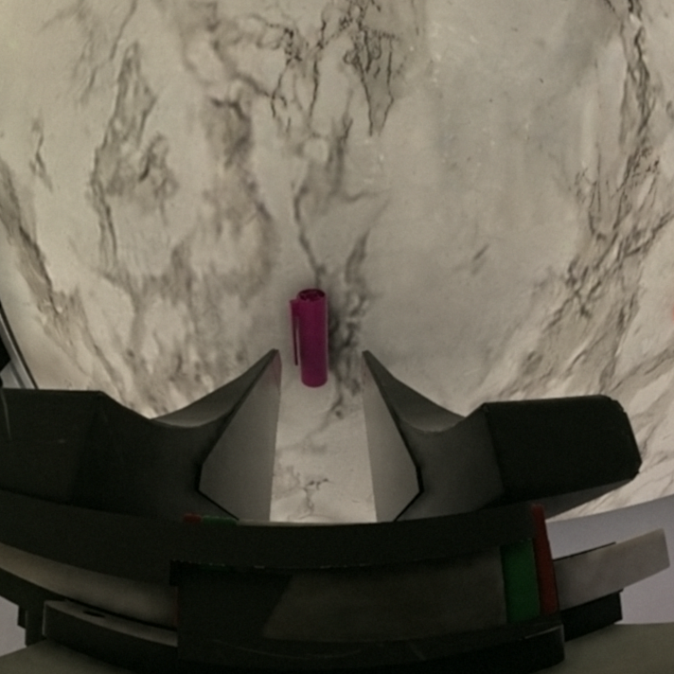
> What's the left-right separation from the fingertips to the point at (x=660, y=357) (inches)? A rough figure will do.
Right: 8in.
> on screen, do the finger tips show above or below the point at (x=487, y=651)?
Above.
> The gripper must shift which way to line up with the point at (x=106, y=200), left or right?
Left.
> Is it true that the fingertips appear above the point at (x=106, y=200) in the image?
No.
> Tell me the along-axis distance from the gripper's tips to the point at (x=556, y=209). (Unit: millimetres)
37mm.
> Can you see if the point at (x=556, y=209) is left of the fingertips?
No.
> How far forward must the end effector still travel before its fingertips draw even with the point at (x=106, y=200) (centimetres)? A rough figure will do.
4cm.
